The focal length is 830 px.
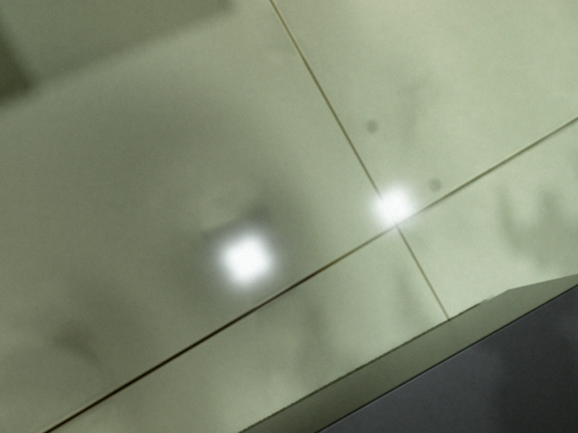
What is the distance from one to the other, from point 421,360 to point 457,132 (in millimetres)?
453

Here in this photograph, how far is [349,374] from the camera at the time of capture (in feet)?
3.68

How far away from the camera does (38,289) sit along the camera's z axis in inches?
39.57

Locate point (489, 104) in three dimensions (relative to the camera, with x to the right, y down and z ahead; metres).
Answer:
(0.317, -0.177, 1.301)

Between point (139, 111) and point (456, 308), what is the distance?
0.53m

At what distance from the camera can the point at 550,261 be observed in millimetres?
1278

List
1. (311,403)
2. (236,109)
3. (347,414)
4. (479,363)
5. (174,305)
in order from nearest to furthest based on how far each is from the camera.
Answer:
(347,414) < (479,363) < (311,403) < (174,305) < (236,109)

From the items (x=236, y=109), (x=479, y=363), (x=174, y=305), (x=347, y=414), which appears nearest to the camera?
(x=347, y=414)

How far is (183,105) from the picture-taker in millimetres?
1121

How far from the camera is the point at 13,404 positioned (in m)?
0.97

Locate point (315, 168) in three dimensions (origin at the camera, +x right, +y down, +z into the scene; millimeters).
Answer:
(38, -69, 1170)

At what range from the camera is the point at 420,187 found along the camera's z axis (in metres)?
1.22

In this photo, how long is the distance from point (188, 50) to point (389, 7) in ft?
1.09

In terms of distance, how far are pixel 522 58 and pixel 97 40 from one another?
26.73 inches

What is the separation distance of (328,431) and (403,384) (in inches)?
3.86

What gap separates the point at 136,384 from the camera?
102.1 cm

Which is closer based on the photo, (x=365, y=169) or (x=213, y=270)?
(x=213, y=270)

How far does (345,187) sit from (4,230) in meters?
0.46

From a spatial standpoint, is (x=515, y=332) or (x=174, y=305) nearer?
(x=515, y=332)

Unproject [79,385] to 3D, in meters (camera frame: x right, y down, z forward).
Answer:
(-0.251, 0.204, 0.997)

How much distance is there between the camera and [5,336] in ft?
3.22

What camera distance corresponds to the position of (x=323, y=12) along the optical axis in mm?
1230
